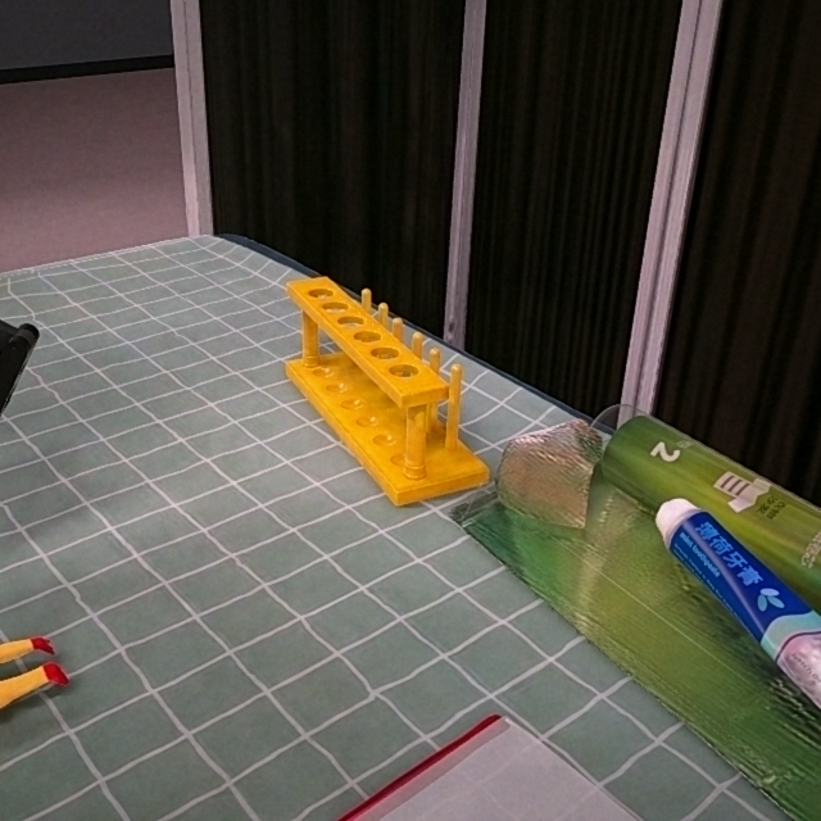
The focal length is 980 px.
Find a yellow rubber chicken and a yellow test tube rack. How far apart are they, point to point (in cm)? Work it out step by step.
Yellow rubber chicken: pixel (37, 675), depth ≈ 49.9 cm
Yellow test tube rack: pixel (395, 413), depth ≈ 78.1 cm
Difference across the image ≈ 22.2 cm
Depth difference = 78.1 - 49.9 = 28.2 cm
Distance = √(difference across the image² + depth difference²) = √(22.2² + 28.2²) = 35.9 cm
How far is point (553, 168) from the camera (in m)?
1.255
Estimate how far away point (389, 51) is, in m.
1.353
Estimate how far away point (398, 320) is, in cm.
77.2
